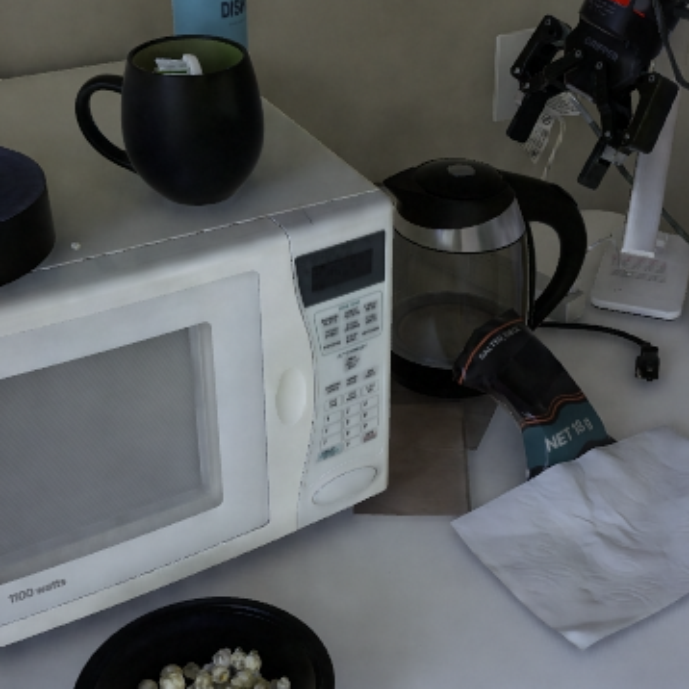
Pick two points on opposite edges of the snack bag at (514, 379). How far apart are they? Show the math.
Actual span ≈ 15.5 cm
Endpoints: (477, 327), (572, 459)
Span in pixels = √((572 − 477)² + (459 − 327)²) = 163 px
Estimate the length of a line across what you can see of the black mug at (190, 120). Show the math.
Actual span ≈ 14.1 cm
Endpoints: (76, 120), (263, 120)
Span in pixels = 263 − 76 = 187 px
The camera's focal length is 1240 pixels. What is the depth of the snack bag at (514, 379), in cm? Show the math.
Depth = focal length × actual span / span in pixels = 1240 × 15.5 / 163 = 117.9 cm
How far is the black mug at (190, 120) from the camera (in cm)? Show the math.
Depth = focal length × actual span / span in pixels = 1240 × 14.1 / 187 = 93.5 cm
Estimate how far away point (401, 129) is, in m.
1.454
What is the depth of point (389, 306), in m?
1.027
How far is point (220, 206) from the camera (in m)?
0.951
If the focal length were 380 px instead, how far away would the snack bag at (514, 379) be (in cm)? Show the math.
Depth = focal length × actual span / span in pixels = 380 × 15.5 / 163 = 36.1 cm
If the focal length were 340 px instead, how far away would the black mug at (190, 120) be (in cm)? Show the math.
Depth = focal length × actual span / span in pixels = 340 × 14.1 / 187 = 25.6 cm
